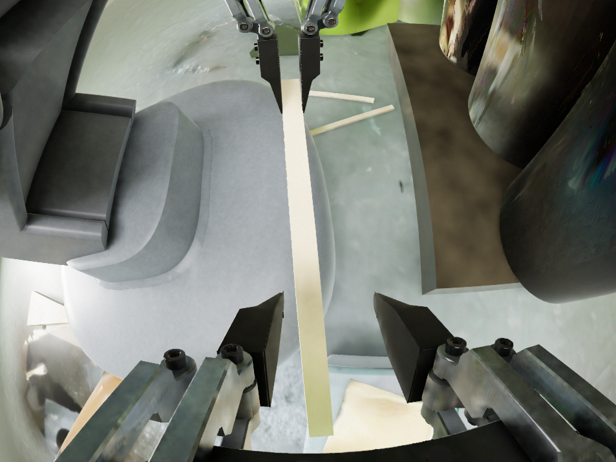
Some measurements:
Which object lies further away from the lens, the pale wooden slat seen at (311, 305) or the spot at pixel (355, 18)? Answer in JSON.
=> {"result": "spot at pixel (355, 18)"}
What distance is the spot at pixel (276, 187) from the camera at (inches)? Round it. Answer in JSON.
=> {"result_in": 13}
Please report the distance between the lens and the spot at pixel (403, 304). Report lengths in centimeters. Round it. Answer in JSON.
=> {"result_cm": 9}
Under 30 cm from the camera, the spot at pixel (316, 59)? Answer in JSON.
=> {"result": true}
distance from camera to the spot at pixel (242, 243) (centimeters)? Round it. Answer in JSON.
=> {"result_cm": 31}
